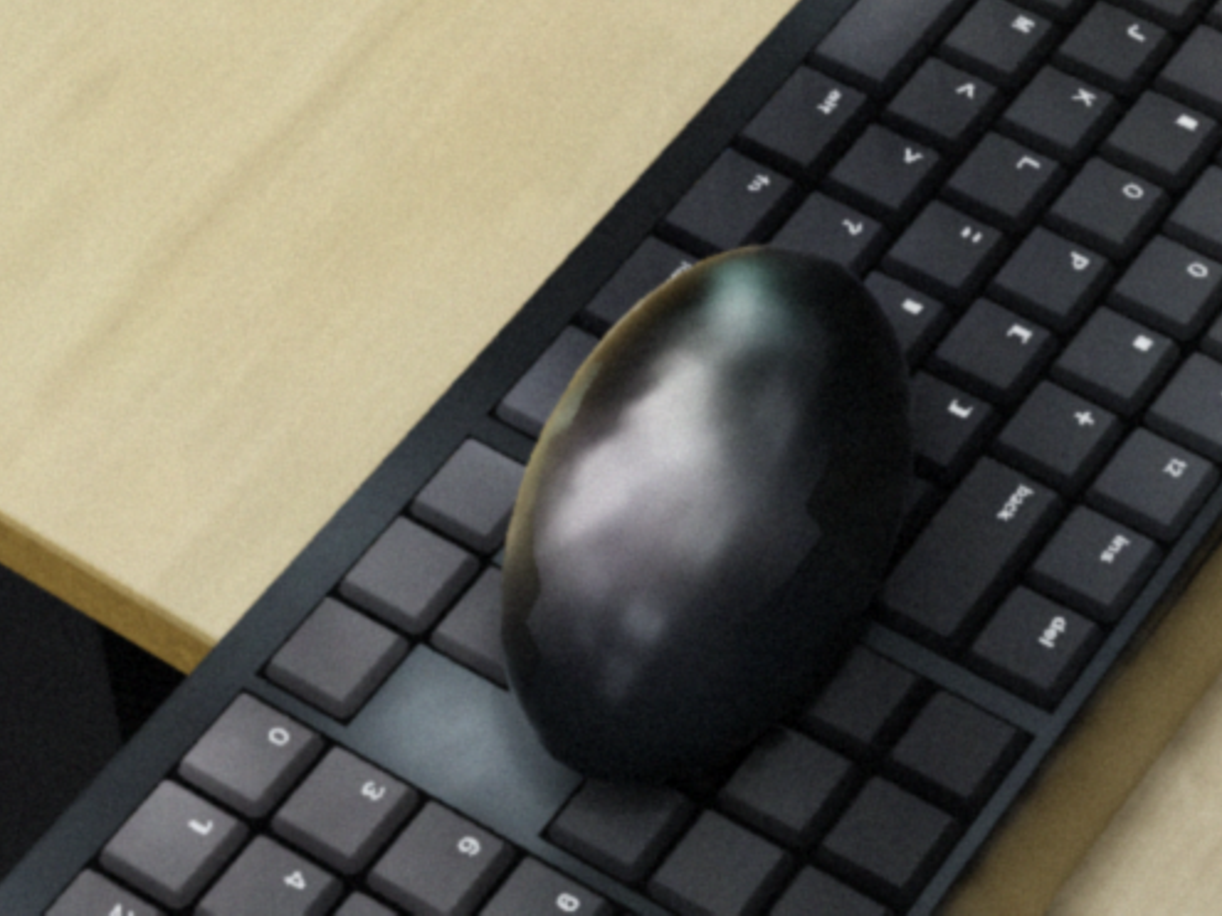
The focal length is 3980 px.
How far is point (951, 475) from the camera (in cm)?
67.4
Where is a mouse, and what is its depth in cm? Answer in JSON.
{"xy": [677, 532], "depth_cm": 62.2}
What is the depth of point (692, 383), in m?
0.639
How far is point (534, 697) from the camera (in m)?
0.624
